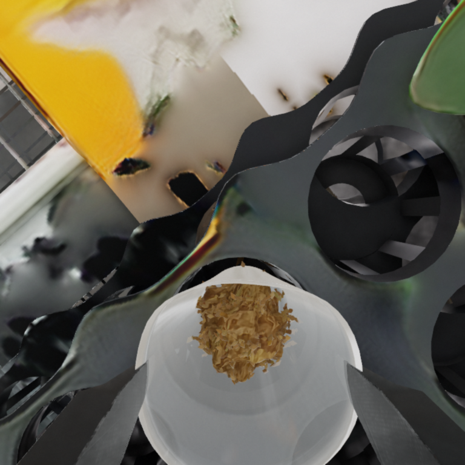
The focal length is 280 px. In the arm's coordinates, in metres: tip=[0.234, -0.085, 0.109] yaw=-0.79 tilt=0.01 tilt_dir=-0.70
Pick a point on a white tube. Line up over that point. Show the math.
White tube: at (31, 199)
Where the gripper would land: (242, 335)
Offset right in the picture ≈ -0.150 m
Offset up in the picture ≈ 0.069 m
Picture right, in the arm's axes = (cos(yaw), sin(yaw)) = (cos(-0.79), sin(-0.79)) = (0.704, -0.710)
Picture up, in the arm's axes = (-sin(yaw), cos(yaw)) = (0.710, 0.704)
Move = offset right × picture right + offset up × picture up = -0.150 × (0.704, -0.710) + 0.069 × (0.710, 0.704) = (-0.057, 0.155) m
Goal = tip + move = (0.234, -0.085) + (-0.057, 0.155) = (0.177, 0.070) m
Length of the move = √((-0.057)² + 0.155²) = 0.165 m
Lined up before the move (within 0.02 m)? 0.165 ≥ 0.02, so no
